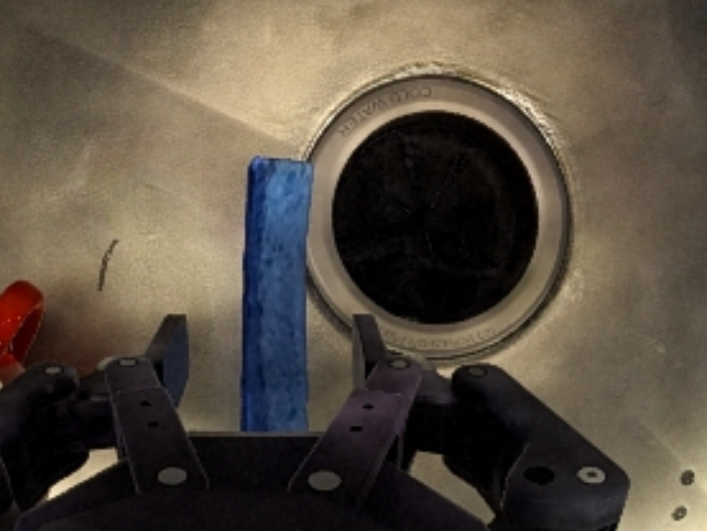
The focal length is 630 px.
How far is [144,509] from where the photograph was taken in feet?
0.20

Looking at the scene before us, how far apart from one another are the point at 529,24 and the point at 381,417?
19.9cm

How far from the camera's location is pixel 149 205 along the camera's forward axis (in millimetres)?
240

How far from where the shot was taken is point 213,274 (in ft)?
0.80

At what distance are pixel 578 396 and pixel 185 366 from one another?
169 millimetres

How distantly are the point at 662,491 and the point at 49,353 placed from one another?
0.28 meters

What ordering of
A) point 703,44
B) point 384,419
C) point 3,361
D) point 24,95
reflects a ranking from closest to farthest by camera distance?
1. point 384,419
2. point 3,361
3. point 24,95
4. point 703,44

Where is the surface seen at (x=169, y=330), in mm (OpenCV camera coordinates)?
(-53, 19, 177)

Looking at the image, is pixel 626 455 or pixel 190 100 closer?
pixel 190 100

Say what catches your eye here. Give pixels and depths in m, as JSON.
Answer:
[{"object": "blue sponge", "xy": [266, 404], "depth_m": 0.175}]

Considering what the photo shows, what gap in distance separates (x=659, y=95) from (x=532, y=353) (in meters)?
0.13

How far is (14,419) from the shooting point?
0.12 meters

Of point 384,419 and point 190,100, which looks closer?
point 384,419

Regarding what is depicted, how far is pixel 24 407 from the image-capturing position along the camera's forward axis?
0.12 m

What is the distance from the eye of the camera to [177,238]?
24.2cm

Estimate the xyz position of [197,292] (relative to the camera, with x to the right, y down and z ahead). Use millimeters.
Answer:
(-61, 11, 244)

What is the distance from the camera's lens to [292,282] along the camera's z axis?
0.616 feet

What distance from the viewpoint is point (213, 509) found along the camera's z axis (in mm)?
63
